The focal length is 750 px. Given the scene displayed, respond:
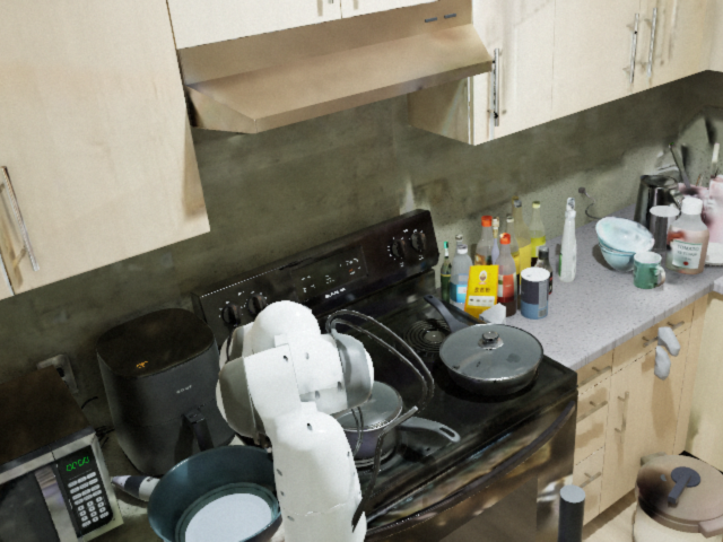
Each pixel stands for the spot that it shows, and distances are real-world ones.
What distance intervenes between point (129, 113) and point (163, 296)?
2.062 feet

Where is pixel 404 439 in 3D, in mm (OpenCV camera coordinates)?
(103, 401, 1768)

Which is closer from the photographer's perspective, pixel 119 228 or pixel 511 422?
pixel 119 228

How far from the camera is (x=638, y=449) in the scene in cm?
255.7

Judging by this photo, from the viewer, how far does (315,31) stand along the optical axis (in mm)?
1603

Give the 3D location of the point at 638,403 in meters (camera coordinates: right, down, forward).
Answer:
(0.917, 0.439, 2.443)

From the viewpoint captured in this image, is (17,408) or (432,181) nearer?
(17,408)

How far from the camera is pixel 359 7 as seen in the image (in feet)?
5.397

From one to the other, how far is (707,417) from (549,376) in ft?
3.441

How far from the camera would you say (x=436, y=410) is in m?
1.862

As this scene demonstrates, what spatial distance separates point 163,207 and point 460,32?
83.0 cm

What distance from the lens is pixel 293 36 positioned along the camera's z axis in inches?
62.09

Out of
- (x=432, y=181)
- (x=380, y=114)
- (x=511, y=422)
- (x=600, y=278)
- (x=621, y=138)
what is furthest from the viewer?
(x=621, y=138)

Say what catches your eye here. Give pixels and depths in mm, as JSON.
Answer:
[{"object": "glass lid", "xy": [504, 353], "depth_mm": 1882}, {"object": "black air fryer", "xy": [157, 386], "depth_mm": 1696}, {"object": "blue bowl", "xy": [237, 466], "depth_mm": 1697}]

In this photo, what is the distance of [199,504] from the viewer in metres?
1.657

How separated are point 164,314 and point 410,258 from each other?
735mm

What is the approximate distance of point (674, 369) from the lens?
251.4cm

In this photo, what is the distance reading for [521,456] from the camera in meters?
1.785
